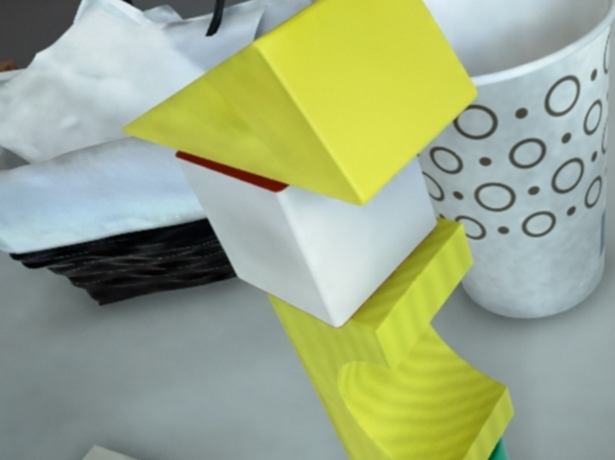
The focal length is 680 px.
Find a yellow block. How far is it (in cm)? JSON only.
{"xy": [279, 99], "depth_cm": 9.0}
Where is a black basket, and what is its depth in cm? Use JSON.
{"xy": [171, 269], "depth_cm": 32.5}
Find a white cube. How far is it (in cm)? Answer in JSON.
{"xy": [255, 218], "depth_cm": 11.3}
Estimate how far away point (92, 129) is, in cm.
36.0
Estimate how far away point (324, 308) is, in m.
0.12
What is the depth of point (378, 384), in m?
0.15
